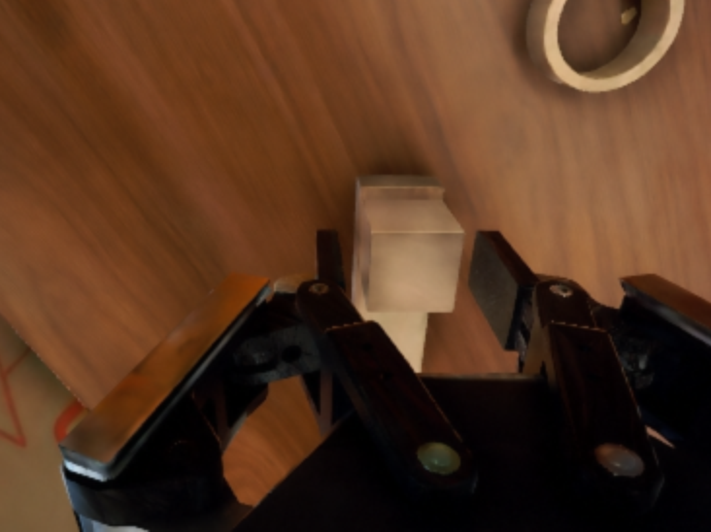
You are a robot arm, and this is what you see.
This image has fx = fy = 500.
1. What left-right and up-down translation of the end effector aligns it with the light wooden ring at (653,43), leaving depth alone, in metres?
0.074 m right, 0.065 m up
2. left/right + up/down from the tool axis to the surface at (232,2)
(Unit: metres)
0.057 m left, 0.076 m up
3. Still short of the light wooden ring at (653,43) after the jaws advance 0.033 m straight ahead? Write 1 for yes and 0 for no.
0
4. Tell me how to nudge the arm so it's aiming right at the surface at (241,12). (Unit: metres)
0.054 m left, 0.073 m up
